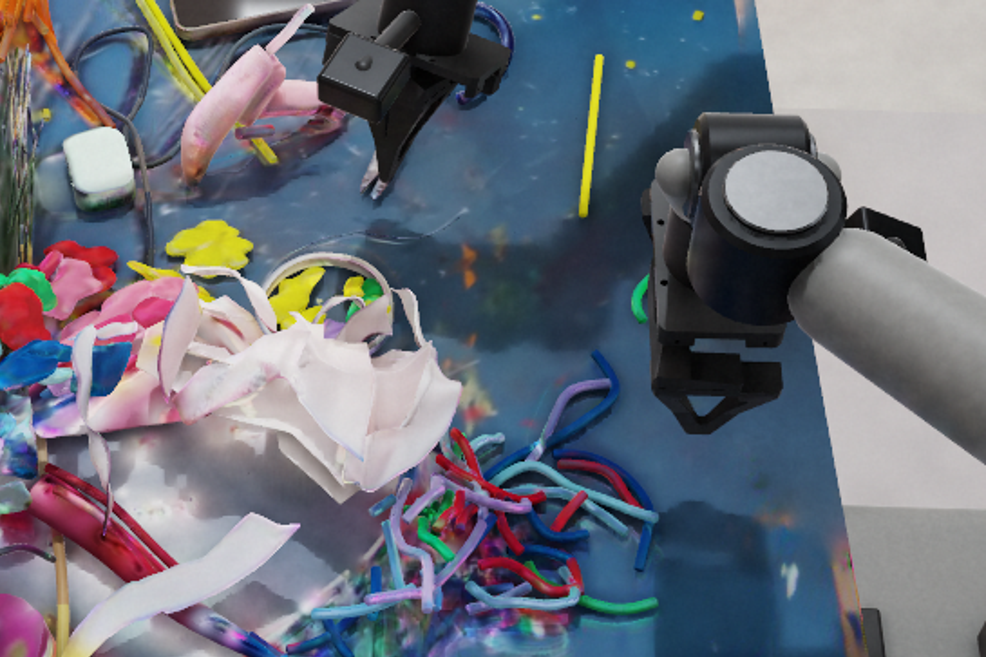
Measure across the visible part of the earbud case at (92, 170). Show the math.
Physical size ≈ 4.2 cm
Edge pixels: (70, 176), (129, 162)
Apparent size = √((129 - 70)² + (176 - 162)²) = 61 px
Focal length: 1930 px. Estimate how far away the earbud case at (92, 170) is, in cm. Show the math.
Distance = focal length × physical size / apparent size = 1930 × 4.2 / 61 = 132.9 cm
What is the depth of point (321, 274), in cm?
128.6
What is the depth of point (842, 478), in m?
2.202
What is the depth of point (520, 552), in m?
1.150
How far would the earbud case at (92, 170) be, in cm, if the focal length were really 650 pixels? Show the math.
Distance = focal length × physical size / apparent size = 650 × 4.2 / 61 = 44.8 cm
